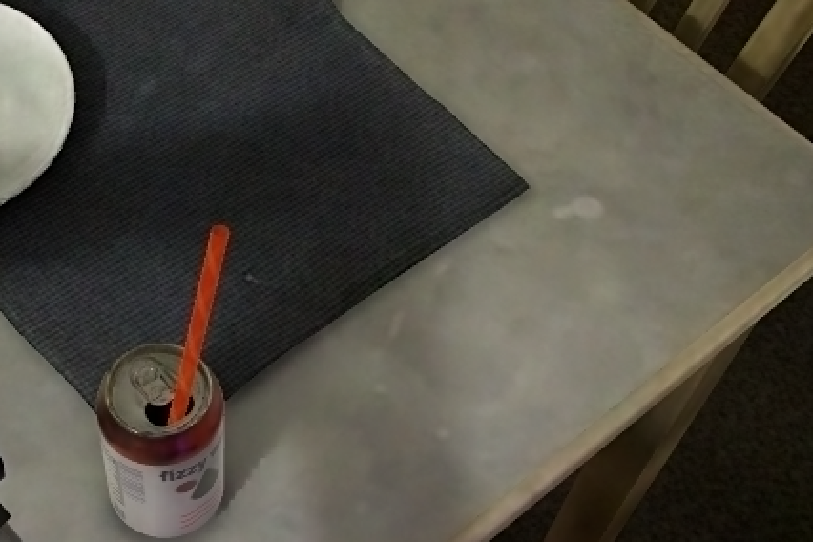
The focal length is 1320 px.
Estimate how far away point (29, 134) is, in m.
0.887
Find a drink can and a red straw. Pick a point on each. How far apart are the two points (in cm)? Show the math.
Drink can: pixel (153, 466), depth ~ 66.6 cm
Red straw: pixel (186, 380), depth ~ 65.3 cm
Offset in the image plane ~ 4.7 cm
Depth offset = 66.6 - 65.3 = 1.3 cm
Straight-line distance = sqrt(offset in the image plane**2 + depth offset**2) = sqrt(4.7**2 + 1.3**2) = 4.9 cm
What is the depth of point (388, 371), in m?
0.815
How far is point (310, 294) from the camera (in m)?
0.840
